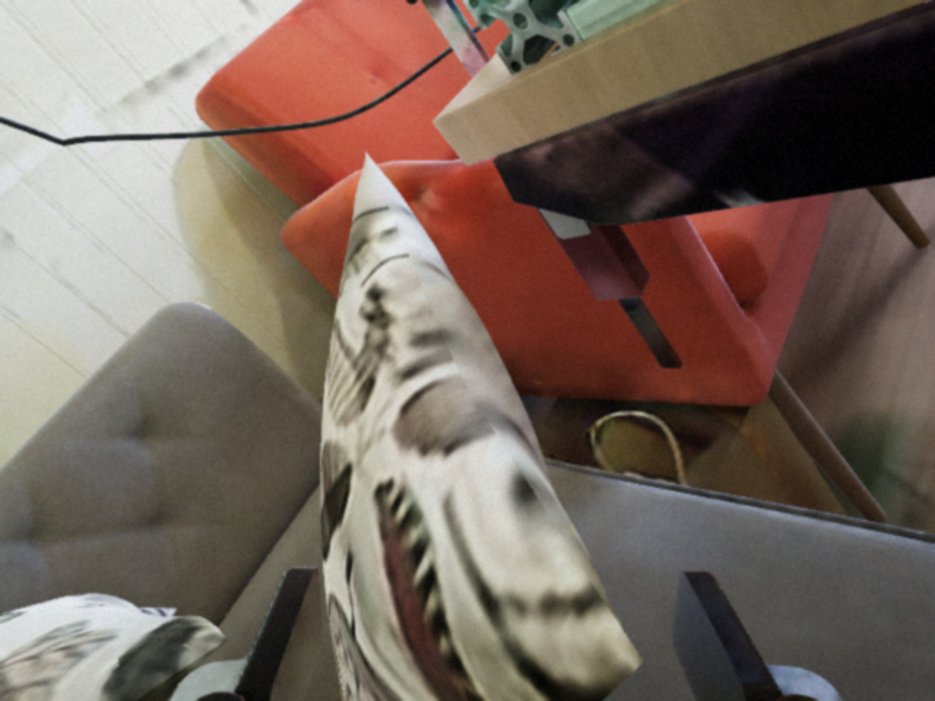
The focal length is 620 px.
**Question:** Follow the gripper's pointing line: does it get within 3 cm of the point at x=409, y=679? (yes/no)
**Answer:** No

**Question:** Follow the gripper's pointing line: does it get within 4.6 cm of the point at x=633, y=259? (yes/no)
**Answer:** No

**Question:** How far left or right, up or down, and forward or back must the fingertips move to reach the point at x=865, y=668 (centimeters)?
**Answer:** Head 21.0 cm right, 16.4 cm down and 13.4 cm forward.

**Question:** How much reach is still needed along the approach axis to get level with the point at x=409, y=679 (centimeters)?
**Answer:** Approx. 1.3 cm.

